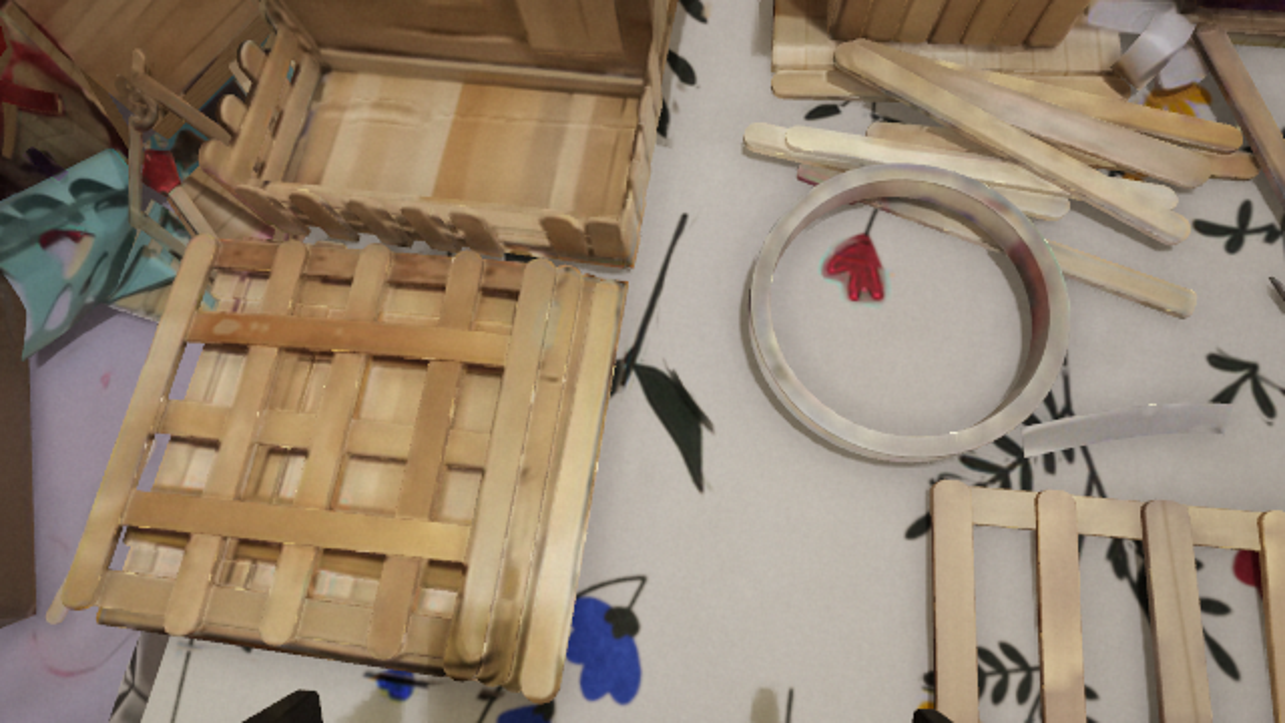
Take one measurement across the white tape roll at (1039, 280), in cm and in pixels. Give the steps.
True span ≈ 8.1 cm
Opposite edges: (749, 312), (1070, 312)
Span in the image = 1070 - 749 = 321 px
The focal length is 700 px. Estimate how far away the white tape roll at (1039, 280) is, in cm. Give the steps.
Distance = focal length · true span / span in the image = 700 · 8.1 / 321 = 17.7 cm
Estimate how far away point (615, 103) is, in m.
0.21
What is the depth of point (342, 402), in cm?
18.6
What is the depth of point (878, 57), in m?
0.21
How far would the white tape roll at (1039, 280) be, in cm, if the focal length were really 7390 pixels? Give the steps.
Distance = focal length · true span / span in the image = 7390 · 8.1 / 321 = 186.5 cm
